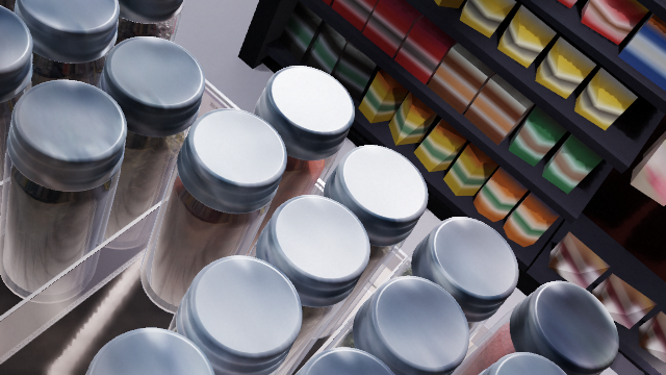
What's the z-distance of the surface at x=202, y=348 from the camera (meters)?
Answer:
0.274 m.
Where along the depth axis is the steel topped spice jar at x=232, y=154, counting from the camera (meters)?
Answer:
0.320 m.
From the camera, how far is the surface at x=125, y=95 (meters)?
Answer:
0.320 m.
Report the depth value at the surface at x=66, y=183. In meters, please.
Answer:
0.301 m.
